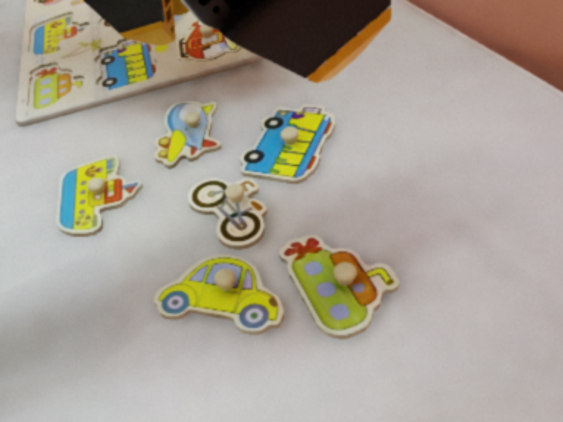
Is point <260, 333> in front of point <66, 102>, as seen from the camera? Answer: yes
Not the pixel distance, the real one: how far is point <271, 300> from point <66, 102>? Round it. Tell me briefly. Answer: 28 centimeters or so.
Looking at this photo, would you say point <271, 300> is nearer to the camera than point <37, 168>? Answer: yes
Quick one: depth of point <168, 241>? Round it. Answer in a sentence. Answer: I'd say 38 centimeters.
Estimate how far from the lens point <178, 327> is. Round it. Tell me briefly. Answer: Looks like 34 centimeters.
